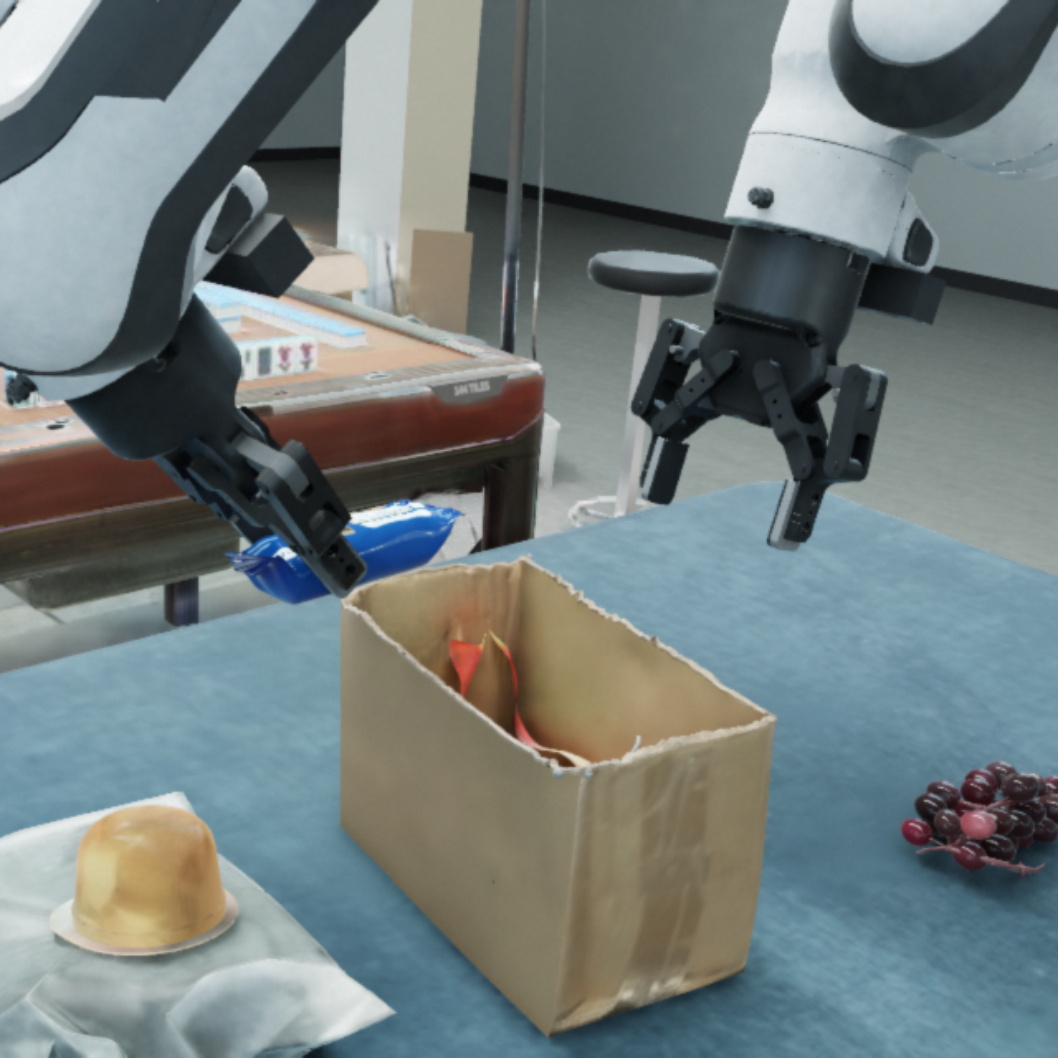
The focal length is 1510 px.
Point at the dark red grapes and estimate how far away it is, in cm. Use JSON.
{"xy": [997, 840], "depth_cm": 91.1}
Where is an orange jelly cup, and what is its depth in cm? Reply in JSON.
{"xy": [118, 903], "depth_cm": 71.0}
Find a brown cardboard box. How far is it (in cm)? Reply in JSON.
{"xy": [420, 769], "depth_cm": 83.0}
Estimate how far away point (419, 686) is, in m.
0.807
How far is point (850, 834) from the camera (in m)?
0.959
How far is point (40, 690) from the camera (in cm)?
108.4
